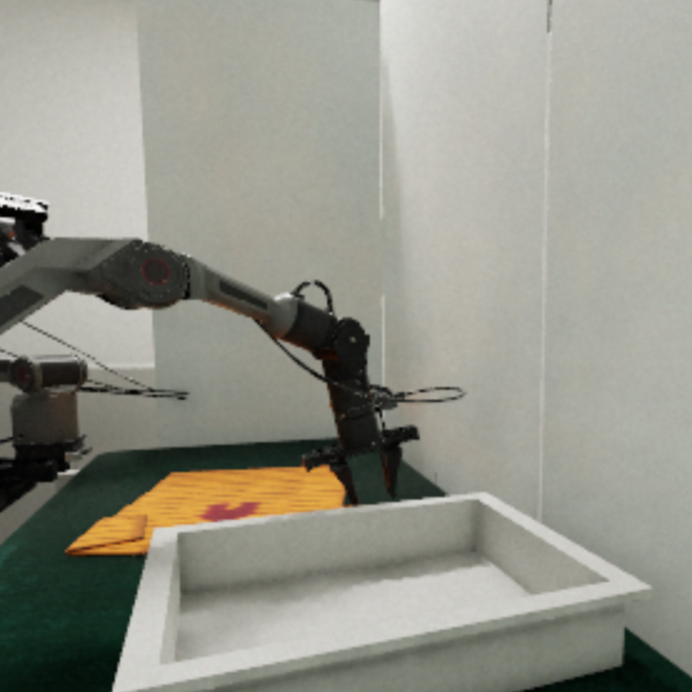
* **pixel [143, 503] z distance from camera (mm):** 942
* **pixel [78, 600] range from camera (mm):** 615
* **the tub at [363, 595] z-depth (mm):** 567
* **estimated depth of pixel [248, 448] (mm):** 1382
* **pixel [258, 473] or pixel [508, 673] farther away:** pixel [258, 473]
